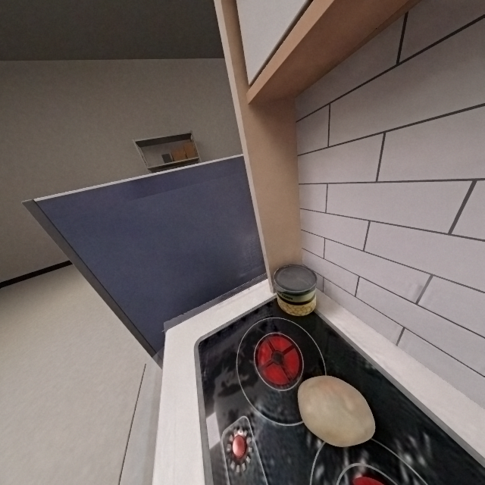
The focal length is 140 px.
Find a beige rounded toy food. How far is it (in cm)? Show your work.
Location: (334, 417)
Endpoints: (303, 421), (365, 400)
Span in pixels = sqrt((365 - 303)^2 + (421 - 400)^2) = 65 px
Real span ≈ 5.4 cm
Depth = focal length * real span / span in pixels = 140 * 5.4 / 65 = 11.6 cm
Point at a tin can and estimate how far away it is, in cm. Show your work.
Location: (291, 284)
Endpoints: (295, 263), (295, 316)
Span in pixels = 316 - 263 = 53 px
Real span ≈ 8.3 cm
Depth = focal length * real span / span in pixels = 140 * 8.3 / 53 = 21.9 cm
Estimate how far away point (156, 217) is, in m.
0.33
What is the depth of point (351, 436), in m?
0.10
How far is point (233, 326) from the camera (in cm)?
22.9
